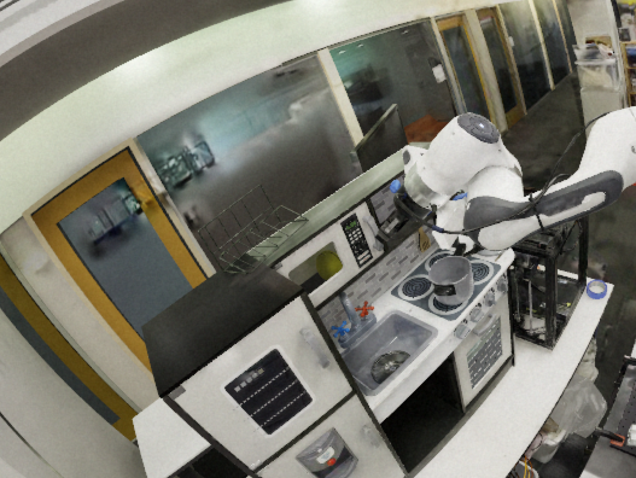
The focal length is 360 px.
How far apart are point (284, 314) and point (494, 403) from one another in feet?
3.234

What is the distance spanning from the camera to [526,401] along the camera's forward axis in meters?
1.042

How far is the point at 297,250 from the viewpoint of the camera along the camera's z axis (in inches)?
29.94

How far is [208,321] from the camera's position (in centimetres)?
62.9

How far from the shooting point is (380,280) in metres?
1.076

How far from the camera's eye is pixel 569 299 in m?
1.228

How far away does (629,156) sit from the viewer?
1.163ft

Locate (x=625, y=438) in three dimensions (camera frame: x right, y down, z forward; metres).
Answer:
(0.806, 0.506, 0.581)

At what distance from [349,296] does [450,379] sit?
0.415m

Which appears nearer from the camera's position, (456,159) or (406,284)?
(456,159)

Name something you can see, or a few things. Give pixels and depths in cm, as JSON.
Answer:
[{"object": "white door", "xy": [299, 389], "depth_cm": 64.0}, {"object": "oven door", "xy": [478, 347], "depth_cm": 101.6}, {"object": "grey pot", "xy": [455, 273], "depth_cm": 98.9}]

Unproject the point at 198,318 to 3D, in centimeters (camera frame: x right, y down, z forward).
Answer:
(-23.2, 15.1, 65.5)

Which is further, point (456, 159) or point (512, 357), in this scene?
point (512, 357)

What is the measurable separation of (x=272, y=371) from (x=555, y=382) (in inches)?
43.07

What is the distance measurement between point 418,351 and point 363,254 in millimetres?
280

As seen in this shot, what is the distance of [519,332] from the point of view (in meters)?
1.277

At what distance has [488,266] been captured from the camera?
0.990 metres

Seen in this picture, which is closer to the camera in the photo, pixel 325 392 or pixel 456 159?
pixel 456 159
